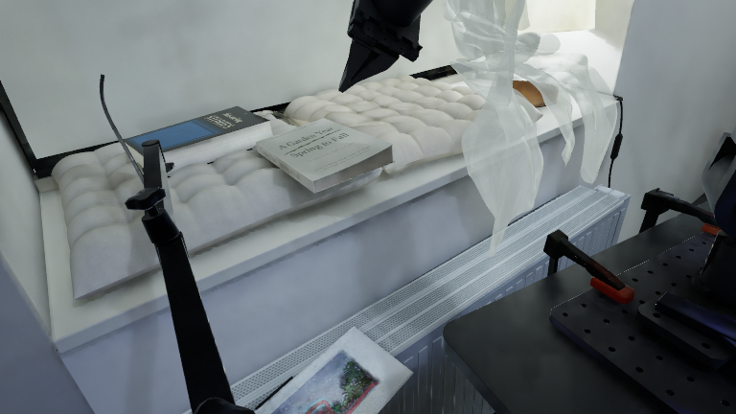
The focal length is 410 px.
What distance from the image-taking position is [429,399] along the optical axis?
76.1 cm

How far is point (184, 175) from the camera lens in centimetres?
64.3

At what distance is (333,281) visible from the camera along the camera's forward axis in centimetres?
66.7

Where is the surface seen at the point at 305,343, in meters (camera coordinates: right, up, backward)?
(-0.103, -0.223, -0.666)

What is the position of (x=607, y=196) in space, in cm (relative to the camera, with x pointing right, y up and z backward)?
(60.6, 2.6, -103.4)

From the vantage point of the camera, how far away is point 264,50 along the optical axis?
36.00 inches

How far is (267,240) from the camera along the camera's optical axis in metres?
0.578

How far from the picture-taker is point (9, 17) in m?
0.651

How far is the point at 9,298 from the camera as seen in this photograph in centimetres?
40.9

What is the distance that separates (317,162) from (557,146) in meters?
0.644

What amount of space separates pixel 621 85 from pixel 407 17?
91.2 centimetres

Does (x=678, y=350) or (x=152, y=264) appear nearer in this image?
(x=678, y=350)

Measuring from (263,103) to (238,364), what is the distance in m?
0.596

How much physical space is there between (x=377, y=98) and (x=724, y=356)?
78.7 cm

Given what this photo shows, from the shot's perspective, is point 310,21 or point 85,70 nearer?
point 85,70

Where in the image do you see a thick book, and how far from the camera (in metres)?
(315,158), 0.608 metres

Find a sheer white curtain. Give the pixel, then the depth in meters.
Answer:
(509, 162), 0.776 meters

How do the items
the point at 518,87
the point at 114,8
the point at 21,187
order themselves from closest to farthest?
the point at 21,187
the point at 114,8
the point at 518,87

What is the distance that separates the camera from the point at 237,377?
2.017ft
